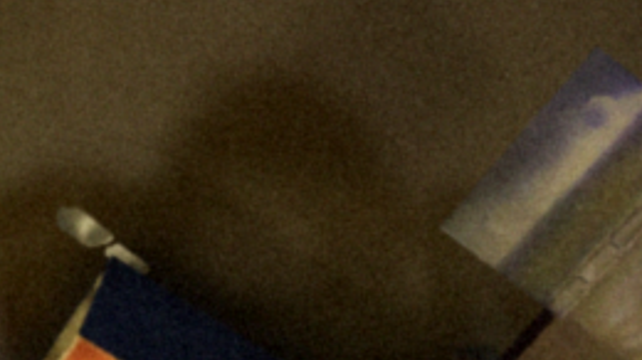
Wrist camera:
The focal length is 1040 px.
Question: What's the distance between the surface at 418,119 and the surface at 556,104?
a: 0.025 metres
b: 0.047 metres
c: 0.164 metres
d: 0.087 metres
Answer: a

Question: Distance of the surface at 569,356 from the lens?
a: 0.211 metres
b: 0.108 metres
Answer: a

Question: Please compute the straight-line distance between the surface at 181,129 and the surface at 569,356.
a: 0.087 metres
b: 0.057 metres
Answer: a

Question: 0.32 metres — is the surface at 282,265 closer than that to the camera?
a: Yes
b: No
Answer: a

Question: Checking: how far is the surface at 181,129 from my camera right now?
a: 0.069 metres
b: 0.194 metres
c: 0.116 metres
d: 0.041 metres
Answer: b

Question: Between the surface at 418,198 and the surface at 282,265, how far is it?
Answer: 0.029 metres

Question: How far away from the viewer does the surface at 556,104 sit?
a: 0.614 metres
b: 1.085 metres
c: 0.347 metres
d: 0.196 metres
Answer: d

